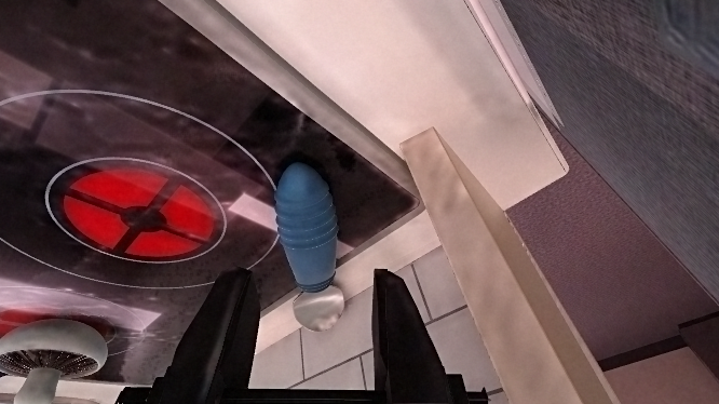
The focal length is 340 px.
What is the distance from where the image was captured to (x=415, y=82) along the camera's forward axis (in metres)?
0.114

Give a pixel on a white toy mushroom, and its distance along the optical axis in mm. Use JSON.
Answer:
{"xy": [46, 349], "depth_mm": 149}

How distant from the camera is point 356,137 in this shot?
12.0cm

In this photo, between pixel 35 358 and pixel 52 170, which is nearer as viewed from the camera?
pixel 52 170

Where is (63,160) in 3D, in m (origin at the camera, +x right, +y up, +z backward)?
(-0.096, 0.013, -0.105)

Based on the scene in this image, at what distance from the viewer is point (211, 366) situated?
0.276ft

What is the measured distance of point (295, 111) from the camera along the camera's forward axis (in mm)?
108

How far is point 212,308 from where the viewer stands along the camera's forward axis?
0.099 meters

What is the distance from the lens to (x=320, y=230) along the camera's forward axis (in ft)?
0.430

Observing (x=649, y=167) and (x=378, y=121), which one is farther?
(x=649, y=167)

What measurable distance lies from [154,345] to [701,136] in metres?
0.390

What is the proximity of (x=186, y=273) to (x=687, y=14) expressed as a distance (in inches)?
10.80

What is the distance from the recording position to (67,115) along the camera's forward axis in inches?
3.75

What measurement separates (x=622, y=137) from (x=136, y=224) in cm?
48.7

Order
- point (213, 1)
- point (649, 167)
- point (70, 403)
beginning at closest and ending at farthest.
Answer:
point (213, 1), point (70, 403), point (649, 167)

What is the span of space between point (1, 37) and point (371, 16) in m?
0.091

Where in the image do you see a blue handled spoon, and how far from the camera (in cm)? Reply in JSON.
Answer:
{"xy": [300, 220], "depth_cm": 12.5}

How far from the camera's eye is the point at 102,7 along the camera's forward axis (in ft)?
0.259

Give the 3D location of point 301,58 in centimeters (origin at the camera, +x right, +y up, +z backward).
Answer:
(-1.8, 4.2, -10.1)
